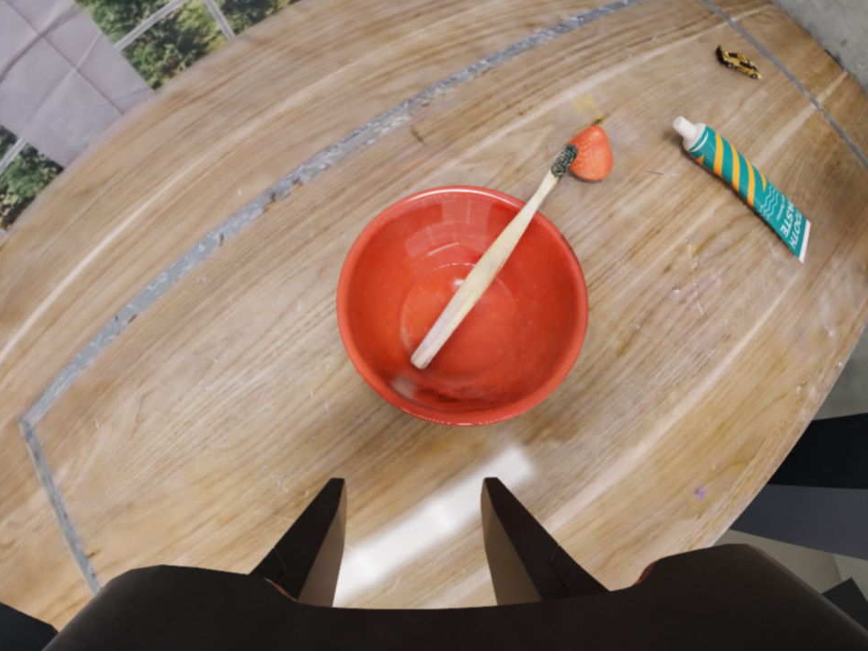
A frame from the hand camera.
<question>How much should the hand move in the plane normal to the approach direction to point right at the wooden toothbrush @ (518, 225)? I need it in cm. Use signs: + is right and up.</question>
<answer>[7.5, 4.4]</answer>
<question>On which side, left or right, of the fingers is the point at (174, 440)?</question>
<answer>left</answer>
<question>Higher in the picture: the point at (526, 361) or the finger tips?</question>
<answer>The point at (526, 361)</answer>
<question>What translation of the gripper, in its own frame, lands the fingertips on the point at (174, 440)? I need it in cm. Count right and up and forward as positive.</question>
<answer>[-19.3, -12.0, 16.6]</answer>
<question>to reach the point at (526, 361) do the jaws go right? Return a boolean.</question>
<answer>True</answer>
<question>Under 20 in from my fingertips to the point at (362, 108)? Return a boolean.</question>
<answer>True</answer>
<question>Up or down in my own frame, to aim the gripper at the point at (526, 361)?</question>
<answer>down</answer>
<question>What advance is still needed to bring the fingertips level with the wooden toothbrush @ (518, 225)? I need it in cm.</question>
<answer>19.5</answer>
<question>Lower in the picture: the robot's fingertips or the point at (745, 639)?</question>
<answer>The point at (745, 639)</answer>
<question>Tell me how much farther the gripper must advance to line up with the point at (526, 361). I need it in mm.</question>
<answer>170</answer>
